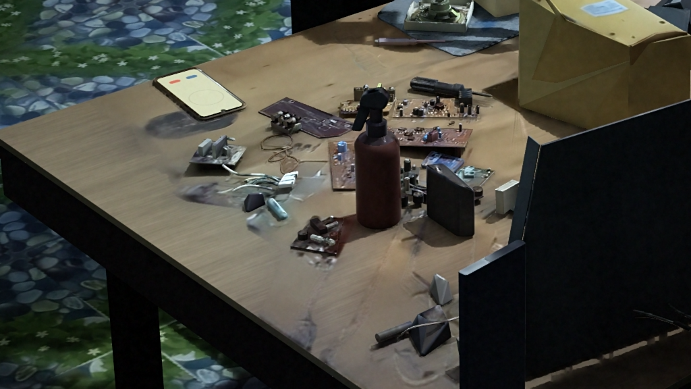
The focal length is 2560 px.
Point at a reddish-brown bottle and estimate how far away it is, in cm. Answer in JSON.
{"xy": [376, 172], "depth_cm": 341.7}
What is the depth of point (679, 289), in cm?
316.5
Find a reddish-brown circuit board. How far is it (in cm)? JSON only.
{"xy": [454, 138], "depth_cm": 364.7}
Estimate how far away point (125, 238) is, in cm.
351.3
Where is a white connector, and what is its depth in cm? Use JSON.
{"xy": [287, 181], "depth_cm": 355.9}
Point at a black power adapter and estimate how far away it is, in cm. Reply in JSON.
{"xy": [459, 200], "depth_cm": 340.6}
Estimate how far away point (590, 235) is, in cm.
302.0
